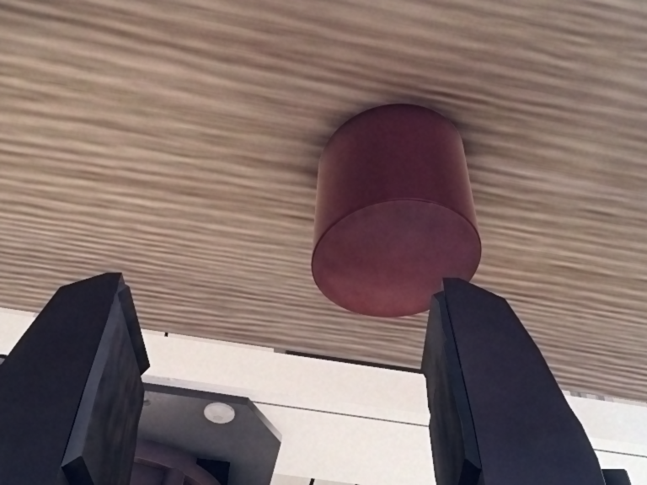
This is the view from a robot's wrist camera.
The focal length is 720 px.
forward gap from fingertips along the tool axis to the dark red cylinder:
44 mm
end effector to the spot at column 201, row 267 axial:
76 mm
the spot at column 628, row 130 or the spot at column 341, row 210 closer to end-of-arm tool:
the spot at column 341, row 210
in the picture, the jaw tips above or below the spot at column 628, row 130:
below
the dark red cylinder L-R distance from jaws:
right by 20 mm
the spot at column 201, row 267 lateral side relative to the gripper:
left
